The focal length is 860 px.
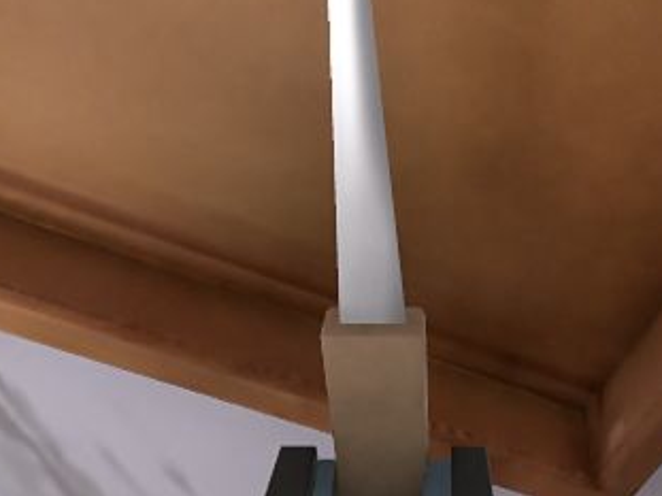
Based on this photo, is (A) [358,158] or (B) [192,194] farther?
(B) [192,194]

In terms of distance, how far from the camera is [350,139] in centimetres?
7.7

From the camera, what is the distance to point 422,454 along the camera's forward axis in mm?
95

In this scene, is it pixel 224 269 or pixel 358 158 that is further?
pixel 224 269

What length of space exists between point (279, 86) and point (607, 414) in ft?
0.257

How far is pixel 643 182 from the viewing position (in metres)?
0.127

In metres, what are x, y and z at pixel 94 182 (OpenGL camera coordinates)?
(-0.035, 0.010, -0.139)

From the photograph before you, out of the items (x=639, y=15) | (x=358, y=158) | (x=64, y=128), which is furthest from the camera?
(x=64, y=128)

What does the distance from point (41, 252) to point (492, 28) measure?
0.076m

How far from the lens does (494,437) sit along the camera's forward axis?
0.142 m

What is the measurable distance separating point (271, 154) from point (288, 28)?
19 mm

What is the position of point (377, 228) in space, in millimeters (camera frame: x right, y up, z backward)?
(5, 2, -82)

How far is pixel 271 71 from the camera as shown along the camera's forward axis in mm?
125

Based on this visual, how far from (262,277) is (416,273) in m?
0.025

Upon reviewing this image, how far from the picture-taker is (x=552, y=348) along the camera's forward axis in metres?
0.146

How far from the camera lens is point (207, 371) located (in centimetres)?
13.5

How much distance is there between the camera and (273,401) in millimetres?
137
